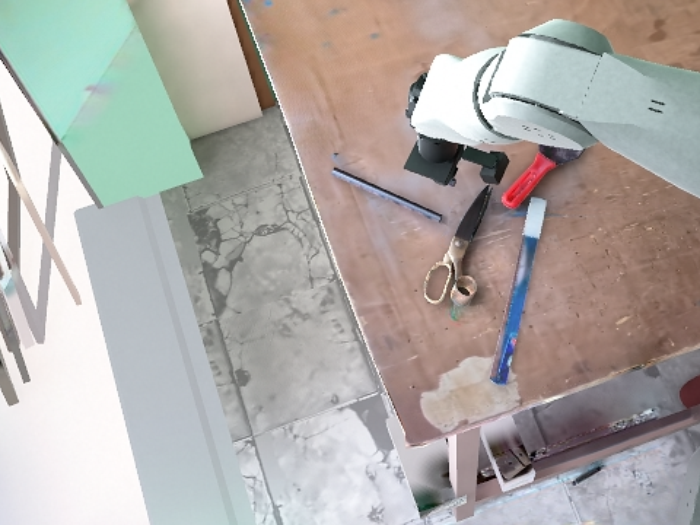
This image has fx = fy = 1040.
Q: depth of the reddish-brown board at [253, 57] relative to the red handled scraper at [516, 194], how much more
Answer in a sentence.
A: The gap is 3.0 feet.
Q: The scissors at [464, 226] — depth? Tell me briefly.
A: Approximately 5.3 feet.
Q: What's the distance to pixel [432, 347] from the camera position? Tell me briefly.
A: About 5.1 feet from the camera.
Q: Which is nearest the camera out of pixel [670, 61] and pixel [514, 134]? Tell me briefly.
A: pixel [514, 134]
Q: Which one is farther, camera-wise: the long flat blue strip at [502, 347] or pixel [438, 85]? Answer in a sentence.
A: It would be the long flat blue strip at [502, 347].
